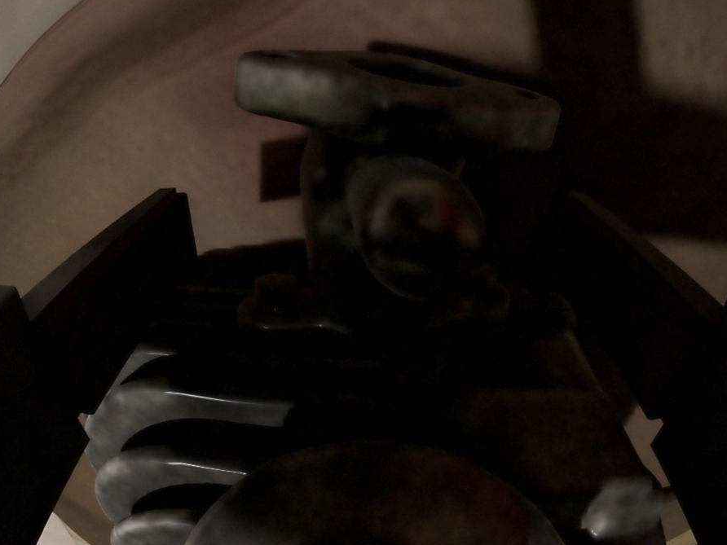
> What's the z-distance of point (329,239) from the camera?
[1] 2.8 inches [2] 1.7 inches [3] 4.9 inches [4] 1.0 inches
[1] 2.8 inches
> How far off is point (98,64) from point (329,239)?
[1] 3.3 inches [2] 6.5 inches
[1] 3.3 inches
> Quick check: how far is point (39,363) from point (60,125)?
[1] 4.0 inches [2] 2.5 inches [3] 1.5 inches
[1] 4.0 inches
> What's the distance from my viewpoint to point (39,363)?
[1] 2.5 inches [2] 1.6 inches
[2] 1.6 inches
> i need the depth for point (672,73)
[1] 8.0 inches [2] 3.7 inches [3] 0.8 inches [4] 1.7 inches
[2] 3.7 inches
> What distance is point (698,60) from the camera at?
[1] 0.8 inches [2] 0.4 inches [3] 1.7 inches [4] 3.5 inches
[4] 3.5 inches
